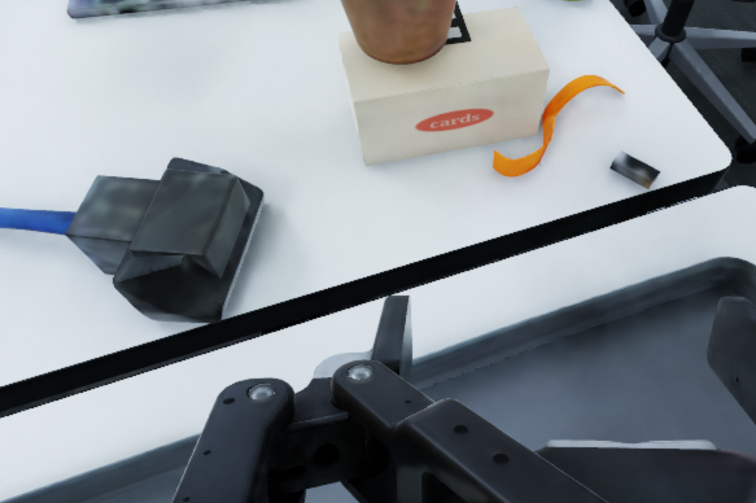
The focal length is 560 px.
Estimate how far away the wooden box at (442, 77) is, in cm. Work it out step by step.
Actual size ~ 13.3 cm
Edges: (349, 95), (544, 59)
Size in the image = sqrt((544 - 349)**2 + (95 - 59)**2) = 198 px
Depth = focal length * actual size / size in the image = 560 * 13.3 / 198 = 37.6 cm
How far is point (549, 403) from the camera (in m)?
0.311
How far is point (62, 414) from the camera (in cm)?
30.6
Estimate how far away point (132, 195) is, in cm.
33.5
